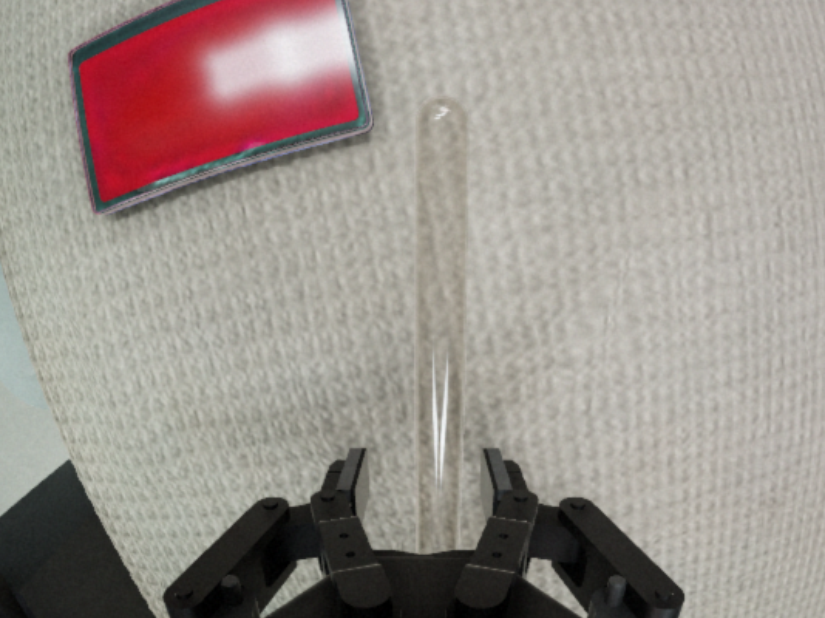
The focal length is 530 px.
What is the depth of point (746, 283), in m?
0.201
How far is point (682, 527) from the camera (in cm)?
24.1
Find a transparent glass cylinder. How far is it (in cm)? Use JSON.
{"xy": [439, 368], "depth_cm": 19.4}
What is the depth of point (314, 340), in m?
0.213
